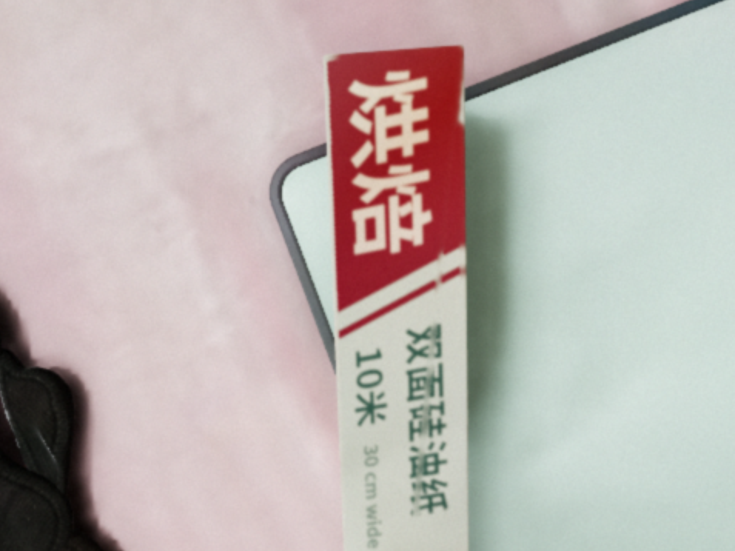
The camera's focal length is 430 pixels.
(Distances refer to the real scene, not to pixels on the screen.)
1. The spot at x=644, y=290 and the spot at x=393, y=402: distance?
About 107 millimeters
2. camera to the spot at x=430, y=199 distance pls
About 125 millimeters
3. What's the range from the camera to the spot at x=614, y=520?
About 150 millimeters
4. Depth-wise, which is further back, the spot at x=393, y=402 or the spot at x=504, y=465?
The spot at x=504, y=465
